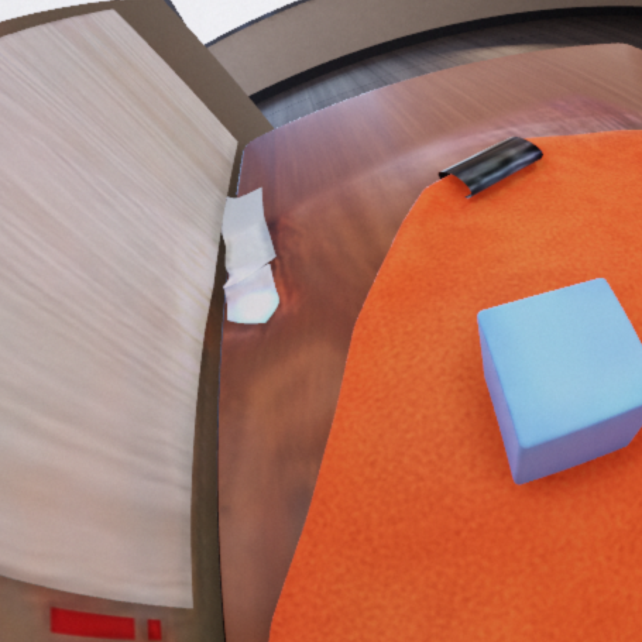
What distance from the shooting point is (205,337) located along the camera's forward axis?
0.150 m

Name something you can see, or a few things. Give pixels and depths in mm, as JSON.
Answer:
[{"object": "blue cube block", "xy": [553, 349], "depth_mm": 63}]

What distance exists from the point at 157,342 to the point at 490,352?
10.0cm

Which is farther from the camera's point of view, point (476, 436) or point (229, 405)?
point (229, 405)

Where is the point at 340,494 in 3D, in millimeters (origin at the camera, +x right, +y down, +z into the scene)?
(5, 42, 89)

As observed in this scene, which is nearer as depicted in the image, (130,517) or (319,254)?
(130,517)

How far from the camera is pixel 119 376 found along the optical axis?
10.1 centimetres

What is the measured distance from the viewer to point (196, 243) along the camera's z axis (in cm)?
17.2

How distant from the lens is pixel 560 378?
2.34 inches

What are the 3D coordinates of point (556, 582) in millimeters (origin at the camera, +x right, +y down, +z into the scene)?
(48, 52, 57)

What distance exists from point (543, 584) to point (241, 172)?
0.846ft

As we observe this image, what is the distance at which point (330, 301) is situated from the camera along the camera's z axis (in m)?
0.135

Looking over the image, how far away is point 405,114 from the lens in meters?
0.211

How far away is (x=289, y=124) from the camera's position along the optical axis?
0.271 metres

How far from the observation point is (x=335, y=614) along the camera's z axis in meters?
0.071

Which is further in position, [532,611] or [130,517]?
[130,517]

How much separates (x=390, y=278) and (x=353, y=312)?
16mm

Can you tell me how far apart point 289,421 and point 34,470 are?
0.231ft
